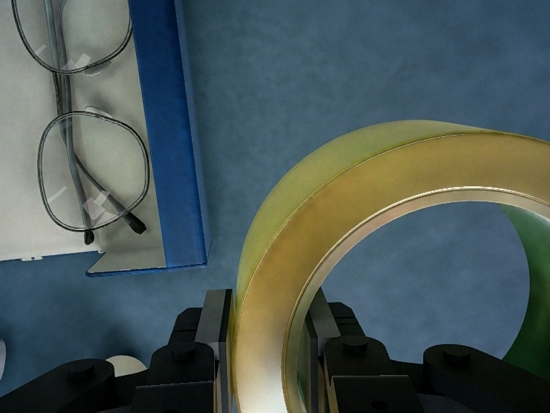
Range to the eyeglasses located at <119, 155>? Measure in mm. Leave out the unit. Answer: 262
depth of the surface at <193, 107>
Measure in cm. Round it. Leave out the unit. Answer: 26
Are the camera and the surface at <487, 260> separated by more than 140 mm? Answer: Yes
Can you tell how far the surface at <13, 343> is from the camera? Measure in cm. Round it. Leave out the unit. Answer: 29
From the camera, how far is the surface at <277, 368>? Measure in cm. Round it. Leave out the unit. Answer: 13
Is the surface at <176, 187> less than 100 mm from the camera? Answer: No
